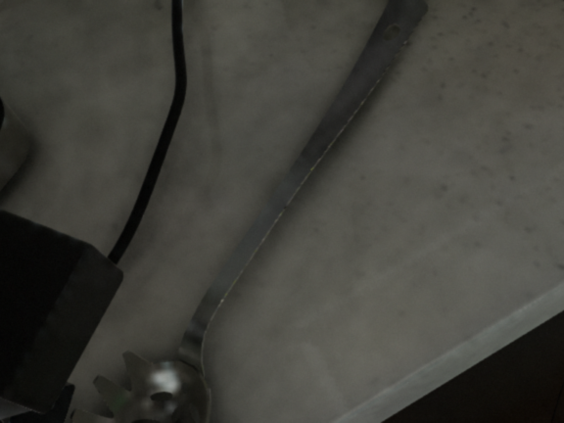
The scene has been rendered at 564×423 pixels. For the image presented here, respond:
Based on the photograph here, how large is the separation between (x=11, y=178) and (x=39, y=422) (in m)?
0.179

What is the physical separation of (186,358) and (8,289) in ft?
0.666

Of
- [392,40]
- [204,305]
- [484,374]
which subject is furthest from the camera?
[484,374]

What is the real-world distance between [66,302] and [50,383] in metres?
0.020

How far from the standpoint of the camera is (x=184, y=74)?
0.431 metres

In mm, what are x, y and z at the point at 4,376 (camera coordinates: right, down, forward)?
(-58, 34, 158)

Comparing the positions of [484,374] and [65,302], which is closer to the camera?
[65,302]

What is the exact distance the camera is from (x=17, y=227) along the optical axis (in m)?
0.175

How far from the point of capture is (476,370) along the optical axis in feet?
1.564

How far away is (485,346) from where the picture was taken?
14.74 inches

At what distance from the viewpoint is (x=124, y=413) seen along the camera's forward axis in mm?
366

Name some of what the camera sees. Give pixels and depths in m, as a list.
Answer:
- power cord (180, 98): 0.422 m
- steel pasta server (407, 13): 0.465 m

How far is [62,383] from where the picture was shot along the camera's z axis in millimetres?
175

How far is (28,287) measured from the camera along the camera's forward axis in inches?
6.56

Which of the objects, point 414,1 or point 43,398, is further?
point 414,1

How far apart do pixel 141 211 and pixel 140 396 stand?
0.322ft

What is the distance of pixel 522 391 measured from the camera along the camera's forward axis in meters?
0.574

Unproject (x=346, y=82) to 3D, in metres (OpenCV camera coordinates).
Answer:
(0.037, -0.075, 0.442)
